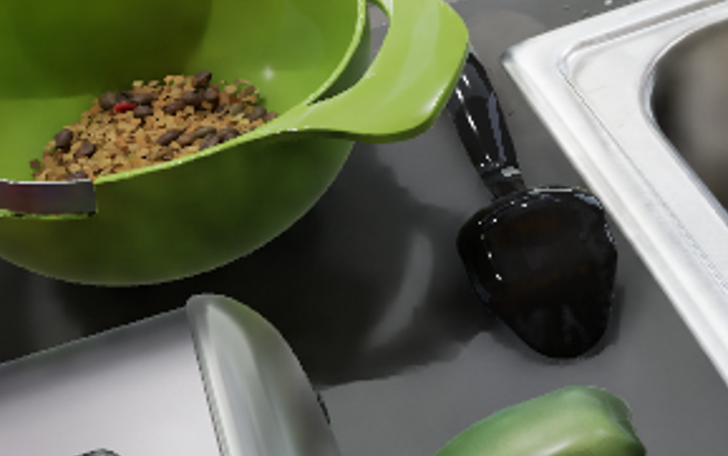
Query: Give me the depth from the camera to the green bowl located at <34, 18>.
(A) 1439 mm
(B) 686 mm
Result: B
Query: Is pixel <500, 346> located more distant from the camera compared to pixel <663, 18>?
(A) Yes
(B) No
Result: B
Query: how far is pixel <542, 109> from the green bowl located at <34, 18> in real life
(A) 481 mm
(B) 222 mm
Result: B
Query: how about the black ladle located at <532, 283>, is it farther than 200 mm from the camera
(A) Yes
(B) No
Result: A
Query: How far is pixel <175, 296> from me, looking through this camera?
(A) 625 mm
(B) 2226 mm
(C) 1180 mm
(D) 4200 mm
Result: A
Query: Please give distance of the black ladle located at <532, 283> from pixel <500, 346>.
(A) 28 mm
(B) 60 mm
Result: A
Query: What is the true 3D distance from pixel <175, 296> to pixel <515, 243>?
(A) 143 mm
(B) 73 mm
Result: A
